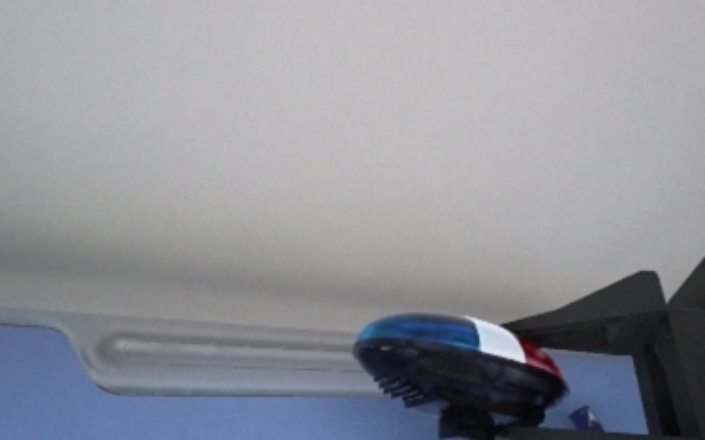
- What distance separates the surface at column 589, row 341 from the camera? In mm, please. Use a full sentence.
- Looking through the camera, the surface at column 589, row 341 is about 248 millimetres away.
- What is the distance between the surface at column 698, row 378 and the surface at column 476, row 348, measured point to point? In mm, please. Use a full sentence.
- The vector from the surface at column 698, row 378 to the surface at column 476, row 348 has a length of 88 millimetres.
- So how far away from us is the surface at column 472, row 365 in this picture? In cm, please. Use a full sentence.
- The z-distance from the camera to the surface at column 472, row 365 is 19.8 centimetres.
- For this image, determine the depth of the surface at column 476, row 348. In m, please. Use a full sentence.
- The distance from the camera to the surface at column 476, row 348 is 0.200 metres.
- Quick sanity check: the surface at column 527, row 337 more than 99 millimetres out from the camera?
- yes
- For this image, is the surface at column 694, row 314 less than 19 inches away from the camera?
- yes
